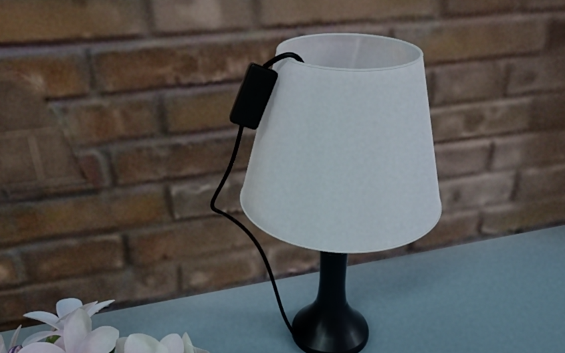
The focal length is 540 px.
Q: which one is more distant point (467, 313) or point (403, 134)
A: Point (467, 313)
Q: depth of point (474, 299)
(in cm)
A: 74.0 centimetres
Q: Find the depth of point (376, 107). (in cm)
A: 47.4 centimetres
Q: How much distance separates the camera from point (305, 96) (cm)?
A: 48.3 centimetres
